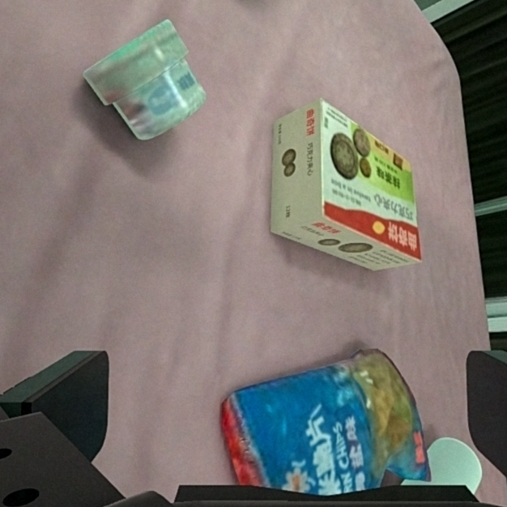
sideways and vertical correction to aim the gripper at the small translucent tub near column 176, row 83?

left 50 mm; up 118 mm

Estimate how much forward motion is left before the fingertips come level with the small translucent tub near column 176, row 83.

119 mm

Tell me how to nudge the arm so it's aiming right at the blue snack bag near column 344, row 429.

right 50 mm; down 90 mm

What's the remaining forward stroke to the blue snack bag?

195 mm

How far is the point at column 137, row 358 in front of your fingers, counting only the direction they point?

128 mm

